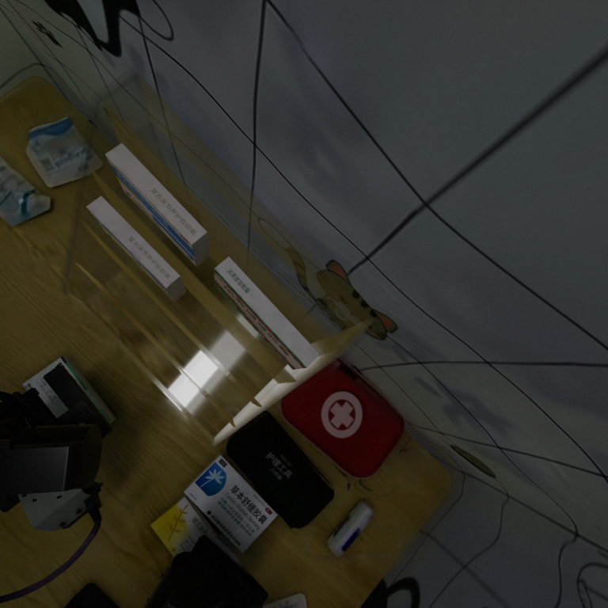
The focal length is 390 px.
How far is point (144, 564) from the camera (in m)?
0.582
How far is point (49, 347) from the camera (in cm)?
60.1
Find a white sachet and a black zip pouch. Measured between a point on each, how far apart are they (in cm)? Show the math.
White sachet: at (62, 152), depth ≈ 63.5 cm
Black zip pouch: at (282, 470), depth ≈ 59.7 cm
Difference in the image plane ≈ 62.1 cm
Depth difference = 63.5 - 59.7 = 3.8 cm
Straight-line distance = sqrt(difference in the image plane^2 + depth difference^2) = sqrt(62.1^2 + 3.8^2) = 62.2 cm
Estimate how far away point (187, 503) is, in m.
0.587
